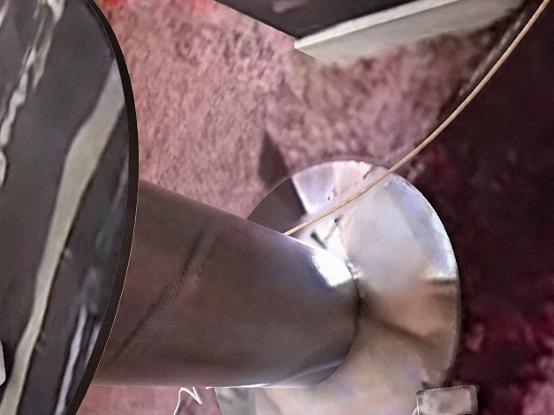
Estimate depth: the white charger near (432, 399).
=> 1.155 m.
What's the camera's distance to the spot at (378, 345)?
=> 1.231 m.
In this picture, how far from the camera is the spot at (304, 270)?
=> 1.200 m.
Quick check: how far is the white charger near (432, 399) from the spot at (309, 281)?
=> 0.183 m.
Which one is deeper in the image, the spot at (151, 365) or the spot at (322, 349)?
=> The spot at (322, 349).
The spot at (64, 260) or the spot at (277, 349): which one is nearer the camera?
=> The spot at (64, 260).
